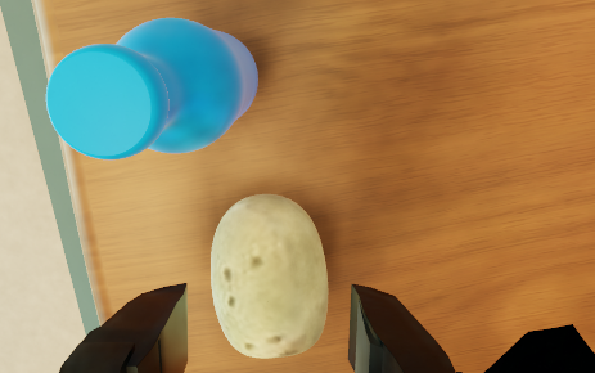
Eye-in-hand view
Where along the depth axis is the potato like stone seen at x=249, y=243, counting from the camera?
Approx. 15 cm.
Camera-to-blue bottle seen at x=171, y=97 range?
Approx. 8 cm.
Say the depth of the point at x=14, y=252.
Approx. 94 cm.
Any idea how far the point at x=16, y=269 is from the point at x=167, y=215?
Approx. 93 cm.
